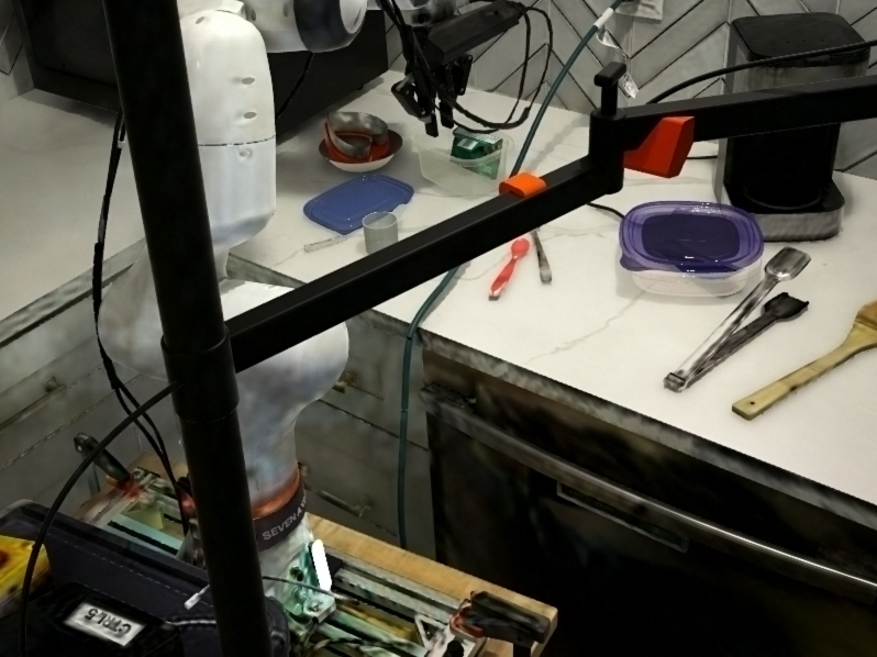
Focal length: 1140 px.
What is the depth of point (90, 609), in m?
0.983
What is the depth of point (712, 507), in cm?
125.4
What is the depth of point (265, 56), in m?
1.015
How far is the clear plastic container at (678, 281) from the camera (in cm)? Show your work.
Actual span ≈ 13.8 cm
Edges: (637, 286), (755, 274)
Span in pixels = sqrt((755 - 637)^2 + (286 - 274)^2) = 119 px
Depth = focal length * actual span / span in pixels = 1140 * 13.8 / 119 = 132.2 cm
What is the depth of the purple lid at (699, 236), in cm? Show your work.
Actual span ≈ 17.2 cm
Edges: (618, 236), (762, 236)
Span in pixels = 762 - 618 = 144 px
Depth = focal length * actual span / span in pixels = 1140 * 17.2 / 144 = 136.2 cm
